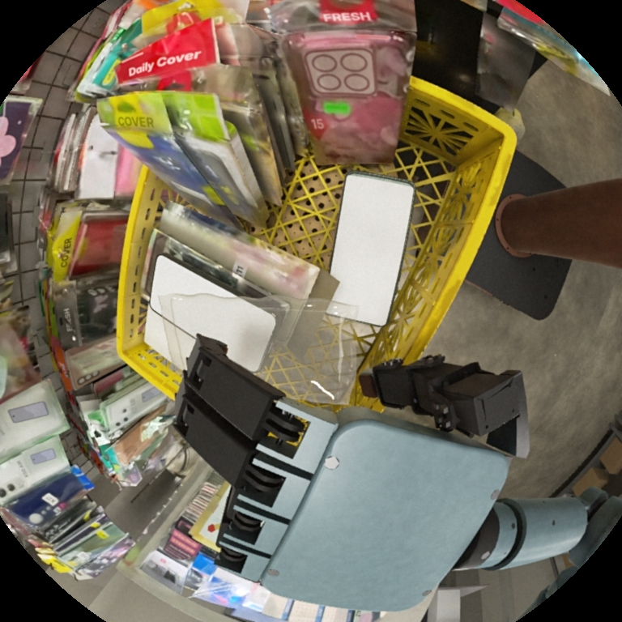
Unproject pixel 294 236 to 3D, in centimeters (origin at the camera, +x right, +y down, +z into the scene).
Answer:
(-2.1, -9.5, 31.7)

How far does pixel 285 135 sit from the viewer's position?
212 mm

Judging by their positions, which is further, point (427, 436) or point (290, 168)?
point (290, 168)

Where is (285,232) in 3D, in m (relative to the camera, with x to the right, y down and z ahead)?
(-0.032, -0.098, 0.309)

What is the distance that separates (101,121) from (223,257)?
187 millimetres

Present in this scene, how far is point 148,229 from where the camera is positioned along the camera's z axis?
25.8 centimetres

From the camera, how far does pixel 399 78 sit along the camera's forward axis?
12.8 centimetres

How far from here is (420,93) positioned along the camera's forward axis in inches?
5.60

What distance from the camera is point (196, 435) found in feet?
0.34

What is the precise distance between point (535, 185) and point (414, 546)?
0.92m

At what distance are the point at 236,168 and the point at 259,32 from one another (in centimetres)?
11.4

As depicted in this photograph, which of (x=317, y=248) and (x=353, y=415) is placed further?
(x=317, y=248)

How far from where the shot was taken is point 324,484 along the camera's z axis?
0.261 feet

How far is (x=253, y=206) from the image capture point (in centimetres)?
23.6

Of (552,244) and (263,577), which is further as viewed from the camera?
(552,244)

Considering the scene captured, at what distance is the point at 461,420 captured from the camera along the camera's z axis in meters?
0.09

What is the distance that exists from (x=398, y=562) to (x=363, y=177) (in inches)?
12.46
